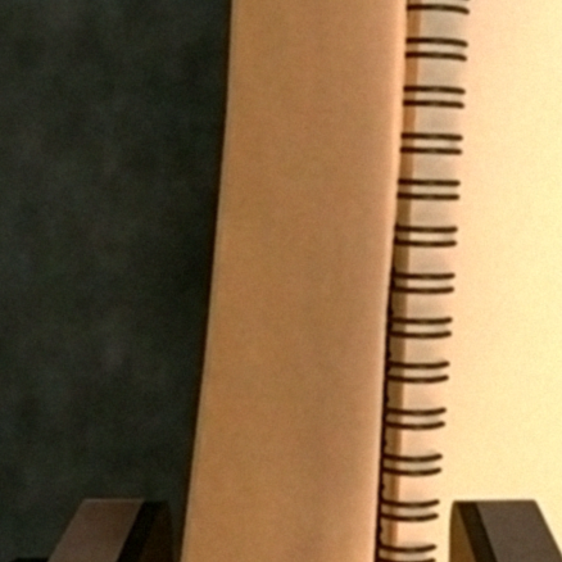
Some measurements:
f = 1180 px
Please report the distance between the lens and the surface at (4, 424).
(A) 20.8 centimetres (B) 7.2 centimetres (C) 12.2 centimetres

(A)

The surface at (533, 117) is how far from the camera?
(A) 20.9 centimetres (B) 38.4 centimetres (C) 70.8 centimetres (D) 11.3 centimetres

(A)

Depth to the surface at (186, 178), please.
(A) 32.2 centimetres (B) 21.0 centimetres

(B)

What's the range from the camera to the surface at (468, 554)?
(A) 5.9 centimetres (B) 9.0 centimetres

(B)

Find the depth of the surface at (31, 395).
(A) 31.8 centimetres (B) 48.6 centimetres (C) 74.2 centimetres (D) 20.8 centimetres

(D)

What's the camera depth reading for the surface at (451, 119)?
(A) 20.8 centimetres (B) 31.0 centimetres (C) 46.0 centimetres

(A)

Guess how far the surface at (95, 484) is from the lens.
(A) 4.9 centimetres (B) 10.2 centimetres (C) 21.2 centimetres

(C)

